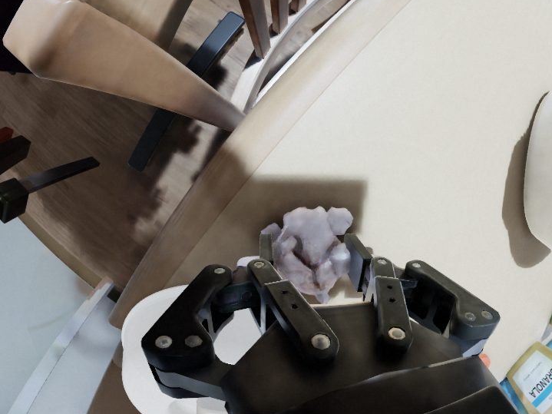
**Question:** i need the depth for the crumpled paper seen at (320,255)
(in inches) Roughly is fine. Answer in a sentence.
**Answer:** The crumpled paper seen at (320,255) has a depth from the camera of 6 inches.

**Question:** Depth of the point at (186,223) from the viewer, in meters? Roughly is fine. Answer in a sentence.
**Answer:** The estimated depth of the point at (186,223) from the camera is 0.17 meters.

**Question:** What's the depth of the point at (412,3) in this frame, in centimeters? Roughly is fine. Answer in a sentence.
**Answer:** From where the picture was taken, the point at (412,3) is about 13 centimeters away.

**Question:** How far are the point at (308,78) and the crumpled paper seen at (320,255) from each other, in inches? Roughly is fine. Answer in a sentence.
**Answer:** The crumpled paper seen at (320,255) lies at a distance from the point at (308,78) of about 4 inches.

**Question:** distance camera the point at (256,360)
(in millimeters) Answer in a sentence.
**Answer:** Relative to the camera, the point at (256,360) sits at a depth of 69 millimeters.

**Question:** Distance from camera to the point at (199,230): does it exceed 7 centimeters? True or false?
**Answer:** true

